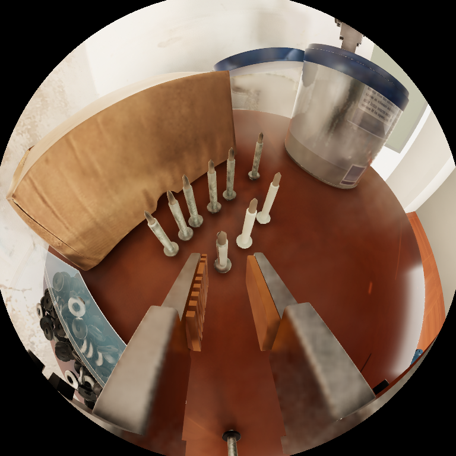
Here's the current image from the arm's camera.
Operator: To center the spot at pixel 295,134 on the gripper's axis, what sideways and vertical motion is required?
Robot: right by 3.5 in, then up by 4.1 in
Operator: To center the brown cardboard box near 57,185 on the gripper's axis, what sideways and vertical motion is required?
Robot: left by 4.5 in, then up by 1.9 in
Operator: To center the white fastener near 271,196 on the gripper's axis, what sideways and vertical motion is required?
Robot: right by 1.3 in, then up by 1.1 in
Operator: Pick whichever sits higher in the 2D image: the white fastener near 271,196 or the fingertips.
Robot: the white fastener near 271,196
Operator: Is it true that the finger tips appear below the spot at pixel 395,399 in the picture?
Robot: no
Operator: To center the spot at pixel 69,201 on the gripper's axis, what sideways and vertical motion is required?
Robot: left by 4.4 in, then up by 1.4 in
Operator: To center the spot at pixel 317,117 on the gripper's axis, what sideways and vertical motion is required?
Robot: right by 3.8 in, then up by 4.5 in
